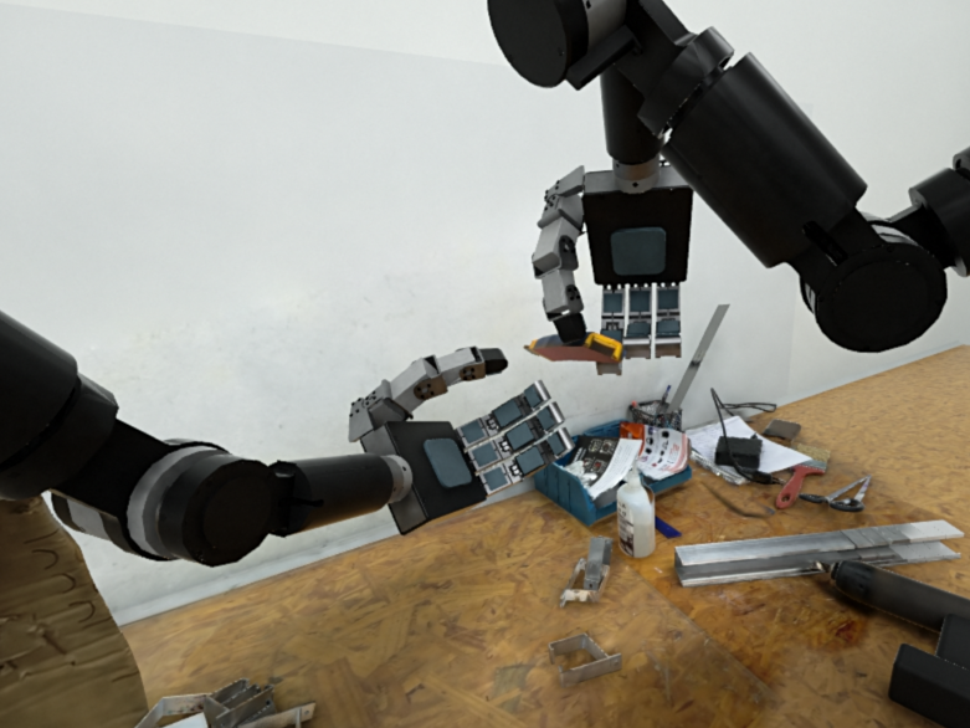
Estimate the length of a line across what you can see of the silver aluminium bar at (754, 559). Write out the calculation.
Real size ≈ 21.7 cm
Opposite edges: (674, 567), (837, 551)
Apparent size = √((837 − 674)² + (567 − 551)²) = 164 px
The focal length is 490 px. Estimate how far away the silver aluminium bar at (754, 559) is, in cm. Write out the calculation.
Distance from the camera = focal length × real size / apparent size = 490 × 21.7 / 164 = 64.8 cm
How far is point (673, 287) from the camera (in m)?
0.546
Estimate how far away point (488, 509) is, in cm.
79.5
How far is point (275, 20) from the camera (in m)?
0.541
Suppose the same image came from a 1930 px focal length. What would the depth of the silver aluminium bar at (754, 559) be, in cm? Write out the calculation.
Distance from the camera = focal length × real size / apparent size = 1930 × 21.7 / 164 = 255.4 cm
